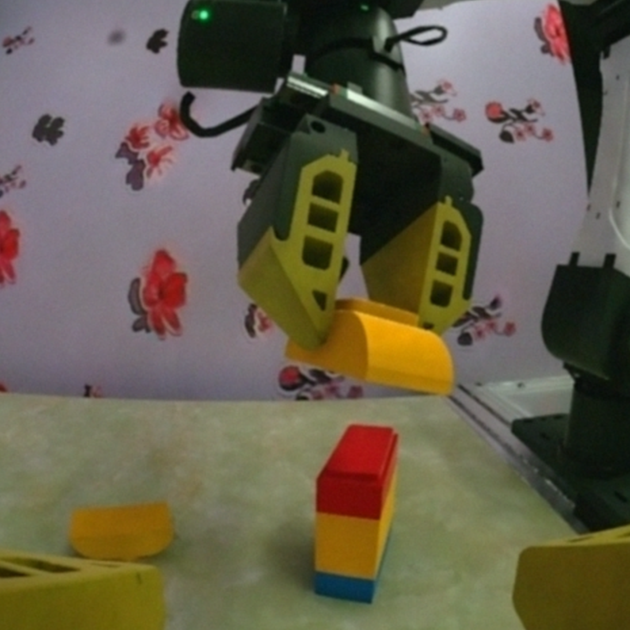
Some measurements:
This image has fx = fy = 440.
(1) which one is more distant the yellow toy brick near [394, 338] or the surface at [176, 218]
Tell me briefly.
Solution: The surface at [176, 218].
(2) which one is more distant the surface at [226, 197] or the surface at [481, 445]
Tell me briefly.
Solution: The surface at [226, 197].
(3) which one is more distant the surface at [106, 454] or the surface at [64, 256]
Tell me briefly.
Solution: The surface at [64, 256].
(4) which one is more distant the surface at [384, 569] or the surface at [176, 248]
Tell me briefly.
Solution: The surface at [176, 248].
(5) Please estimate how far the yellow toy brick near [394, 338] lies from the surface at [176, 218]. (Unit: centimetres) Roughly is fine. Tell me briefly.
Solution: I'd say 49 cm.
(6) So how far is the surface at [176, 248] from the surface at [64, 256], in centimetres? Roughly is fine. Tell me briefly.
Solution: My estimate is 17 cm.
